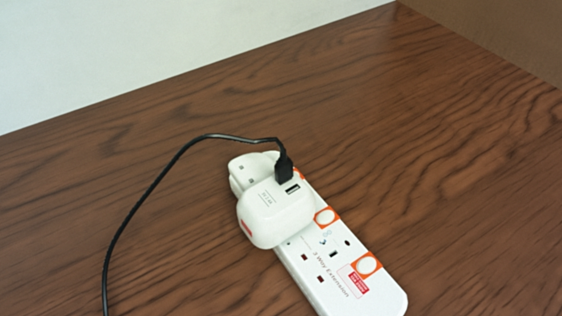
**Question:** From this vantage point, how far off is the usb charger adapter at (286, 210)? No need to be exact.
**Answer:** 11 inches from the camera.

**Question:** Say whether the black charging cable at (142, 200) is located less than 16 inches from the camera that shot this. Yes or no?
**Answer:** Yes

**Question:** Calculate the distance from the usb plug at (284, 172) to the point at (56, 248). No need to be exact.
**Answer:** About 9 inches.

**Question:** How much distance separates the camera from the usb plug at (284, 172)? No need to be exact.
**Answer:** Looks like 11 inches.

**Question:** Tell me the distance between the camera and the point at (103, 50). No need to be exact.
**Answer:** 17 inches from the camera.

